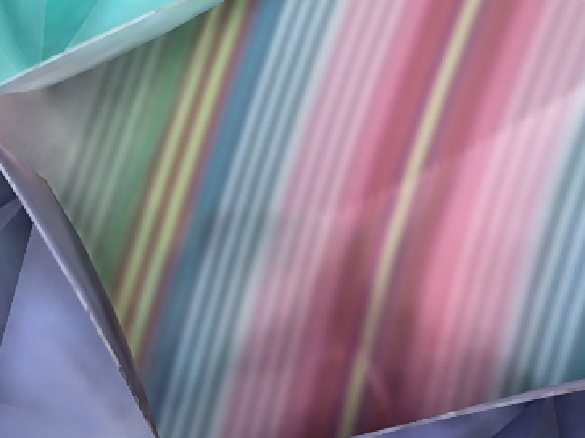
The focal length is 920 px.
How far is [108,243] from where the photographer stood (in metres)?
0.12

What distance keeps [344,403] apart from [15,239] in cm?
4.6

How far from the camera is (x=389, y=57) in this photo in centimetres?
11.9

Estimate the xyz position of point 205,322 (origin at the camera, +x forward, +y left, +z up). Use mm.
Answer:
(116, 11, -13)

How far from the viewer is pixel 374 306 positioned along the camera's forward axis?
0.12 m

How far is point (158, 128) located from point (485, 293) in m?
0.05

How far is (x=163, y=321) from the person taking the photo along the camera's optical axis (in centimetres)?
11.6

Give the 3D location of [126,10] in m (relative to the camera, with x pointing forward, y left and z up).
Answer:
(0.119, 0.021, 0.027)

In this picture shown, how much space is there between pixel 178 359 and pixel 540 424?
46 millimetres

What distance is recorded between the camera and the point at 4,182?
0.11 metres

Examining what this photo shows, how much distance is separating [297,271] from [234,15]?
1.37 inches

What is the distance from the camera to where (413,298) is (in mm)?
116

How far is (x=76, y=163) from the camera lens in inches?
4.69

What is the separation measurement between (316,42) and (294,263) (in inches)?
1.15

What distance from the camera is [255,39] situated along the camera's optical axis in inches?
4.76

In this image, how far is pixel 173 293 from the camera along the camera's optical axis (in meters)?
0.12

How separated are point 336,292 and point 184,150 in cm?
2.7

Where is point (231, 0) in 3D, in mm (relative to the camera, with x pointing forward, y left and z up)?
(122, 8, 29)
